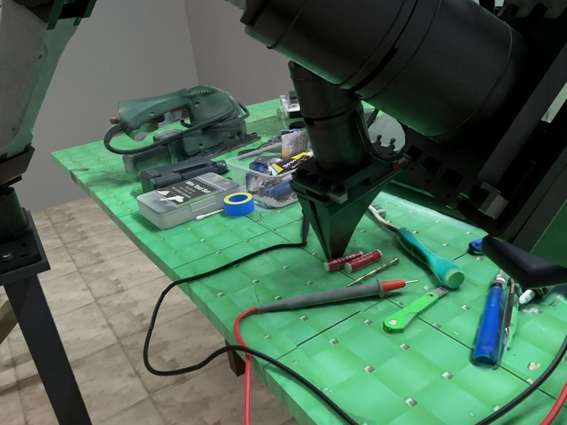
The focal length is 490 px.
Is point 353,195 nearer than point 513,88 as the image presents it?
No

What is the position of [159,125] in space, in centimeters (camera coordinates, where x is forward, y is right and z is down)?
(84.7, -21.2, -14.9)

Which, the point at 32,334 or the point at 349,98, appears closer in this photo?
the point at 349,98

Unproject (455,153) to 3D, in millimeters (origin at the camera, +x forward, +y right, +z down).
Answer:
(219, 76, -26)

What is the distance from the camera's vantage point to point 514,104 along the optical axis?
0.198 metres

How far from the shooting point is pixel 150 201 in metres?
0.680

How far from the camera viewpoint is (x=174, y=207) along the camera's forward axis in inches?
25.58

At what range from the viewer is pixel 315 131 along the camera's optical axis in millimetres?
454

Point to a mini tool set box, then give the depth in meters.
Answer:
(201, 190), 0.696 meters

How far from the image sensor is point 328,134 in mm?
449

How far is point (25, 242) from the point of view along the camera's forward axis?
24.98 inches

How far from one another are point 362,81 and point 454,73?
0.036 metres

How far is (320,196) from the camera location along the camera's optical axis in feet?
1.549

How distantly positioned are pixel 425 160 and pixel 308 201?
0.833 feet

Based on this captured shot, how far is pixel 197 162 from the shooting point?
822 mm

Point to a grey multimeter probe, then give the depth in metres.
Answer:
[332, 296], 0.453 metres

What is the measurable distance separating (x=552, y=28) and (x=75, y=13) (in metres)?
0.475

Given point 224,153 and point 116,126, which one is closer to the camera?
point 116,126

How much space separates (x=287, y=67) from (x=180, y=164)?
1514 millimetres
